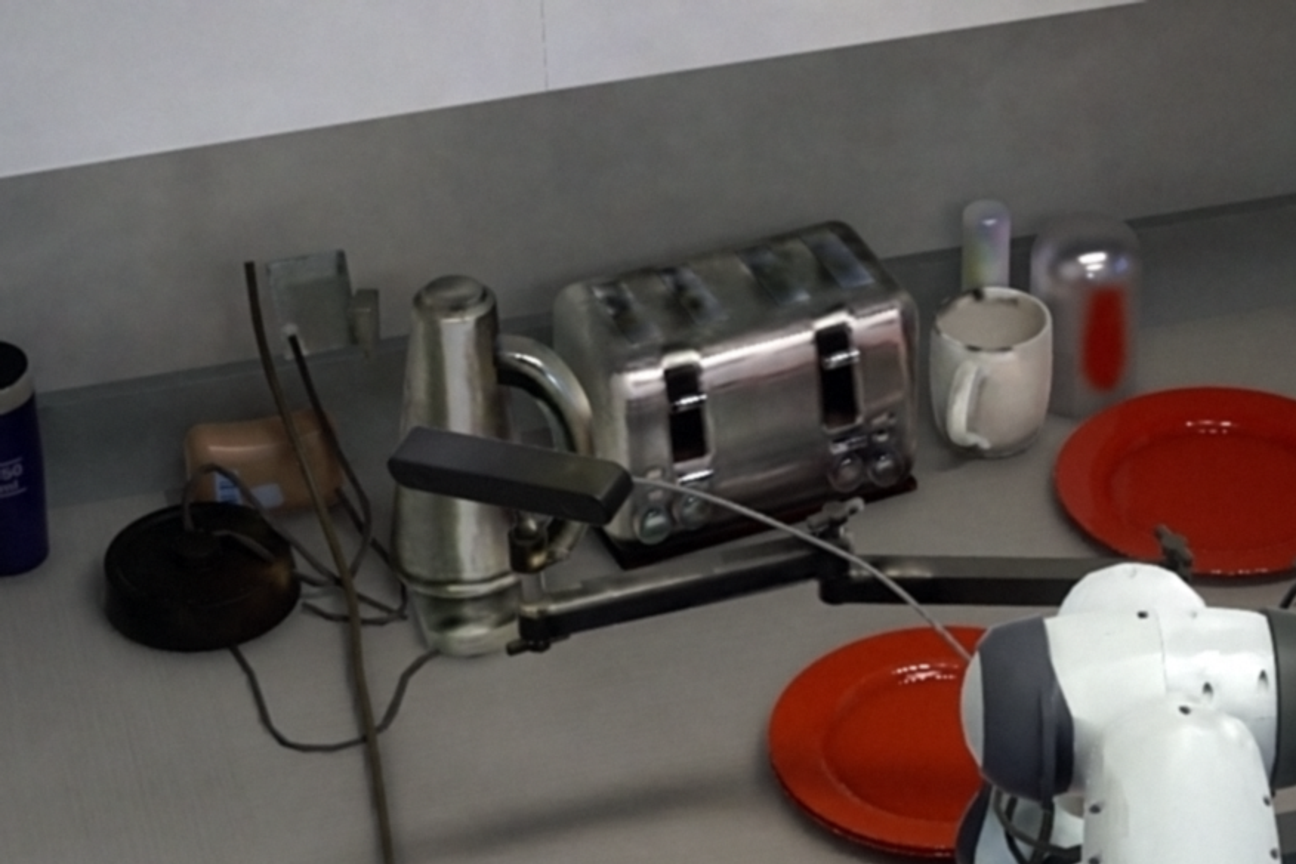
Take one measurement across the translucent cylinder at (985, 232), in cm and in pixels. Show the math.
Actual span: about 7.0 cm
Endpoints: (984, 286), (987, 199)
Apparent span = sqrt((987 - 984)^2 + (286 - 199)^2) = 87 px
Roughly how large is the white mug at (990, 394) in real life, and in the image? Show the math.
Actual span: about 13.9 cm
Endpoints: (990, 287), (990, 457)
Apparent span = 457 - 287 = 170 px
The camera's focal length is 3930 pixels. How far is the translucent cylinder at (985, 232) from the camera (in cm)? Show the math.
Depth = focal length * actual span / apparent span = 3930 * 7.0 / 87 = 316.2 cm
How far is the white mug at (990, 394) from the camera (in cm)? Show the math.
Depth = focal length * actual span / apparent span = 3930 * 13.9 / 170 = 321.3 cm
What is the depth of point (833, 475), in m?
3.097
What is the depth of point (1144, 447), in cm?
319.5
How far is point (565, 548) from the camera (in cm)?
298.9
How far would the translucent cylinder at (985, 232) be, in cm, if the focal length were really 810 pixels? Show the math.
Depth = focal length * actual span / apparent span = 810 * 7.0 / 87 = 65.2 cm
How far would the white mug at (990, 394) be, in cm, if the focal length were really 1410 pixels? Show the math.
Depth = focal length * actual span / apparent span = 1410 * 13.9 / 170 = 115.3 cm
